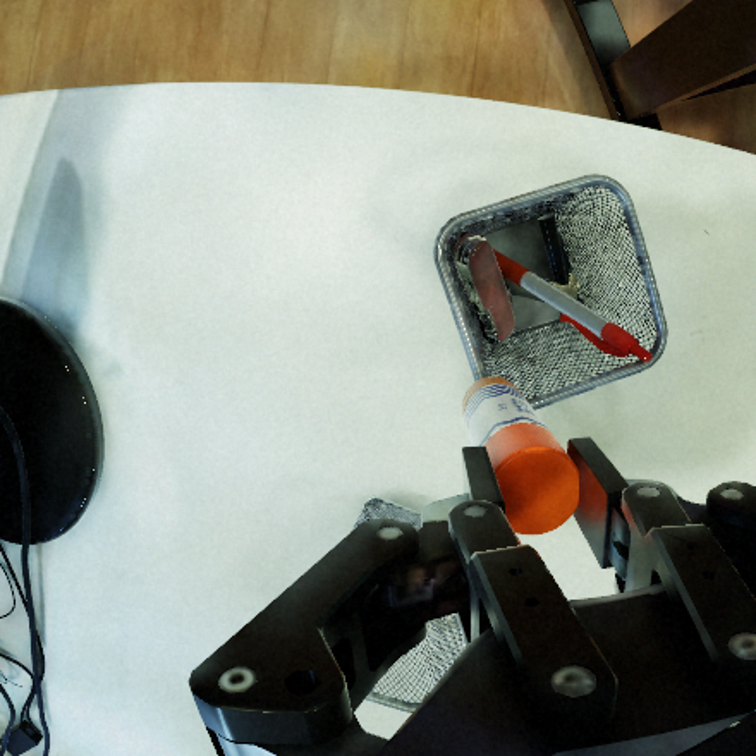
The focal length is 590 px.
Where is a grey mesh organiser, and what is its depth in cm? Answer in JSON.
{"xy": [521, 232], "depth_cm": 36.8}
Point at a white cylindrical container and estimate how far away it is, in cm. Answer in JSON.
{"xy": [483, 399], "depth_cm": 22.1}
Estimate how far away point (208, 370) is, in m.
0.384
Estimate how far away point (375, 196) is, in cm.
36.3
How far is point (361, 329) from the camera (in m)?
0.381
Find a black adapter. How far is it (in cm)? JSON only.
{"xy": [19, 737], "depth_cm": 44.7}
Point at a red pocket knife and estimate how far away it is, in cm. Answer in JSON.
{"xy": [487, 289], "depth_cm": 32.0}
